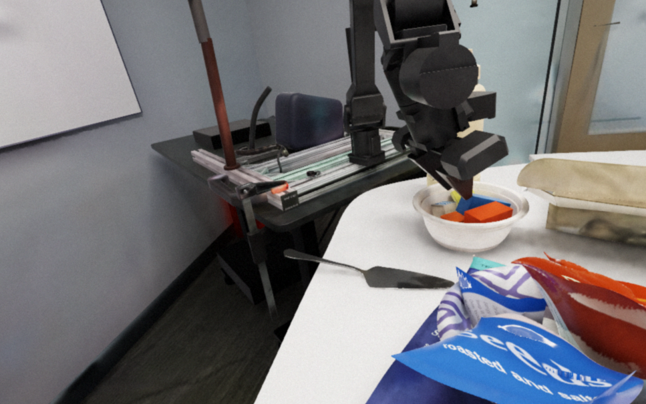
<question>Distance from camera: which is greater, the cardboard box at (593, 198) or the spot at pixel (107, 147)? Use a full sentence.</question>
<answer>Out of the cardboard box at (593, 198) and the spot at pixel (107, 147), the one further from the camera is the spot at pixel (107, 147).</answer>
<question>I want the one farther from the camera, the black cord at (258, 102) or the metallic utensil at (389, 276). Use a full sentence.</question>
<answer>As for the black cord at (258, 102) and the metallic utensil at (389, 276), the farther away is the black cord.</answer>
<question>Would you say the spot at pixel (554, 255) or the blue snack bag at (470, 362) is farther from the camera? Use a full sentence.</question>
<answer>In terms of distance to the camera, between the spot at pixel (554, 255) and the blue snack bag at (470, 362) the larger belongs to the spot at pixel (554, 255).</answer>
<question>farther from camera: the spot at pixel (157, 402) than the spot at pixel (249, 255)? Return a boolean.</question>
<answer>False</answer>
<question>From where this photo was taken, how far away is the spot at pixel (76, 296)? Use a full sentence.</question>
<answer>The distance from the camera to the spot at pixel (76, 296) is 121.3 centimetres.</answer>
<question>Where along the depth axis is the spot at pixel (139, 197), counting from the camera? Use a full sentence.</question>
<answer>The distance from the camera to the spot at pixel (139, 197) comes out to 149.3 centimetres.</answer>
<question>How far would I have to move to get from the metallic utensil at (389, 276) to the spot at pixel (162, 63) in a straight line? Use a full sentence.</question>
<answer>In the real scene, the metallic utensil at (389, 276) and the spot at pixel (162, 63) are separated by 170.9 centimetres, point to point.</answer>
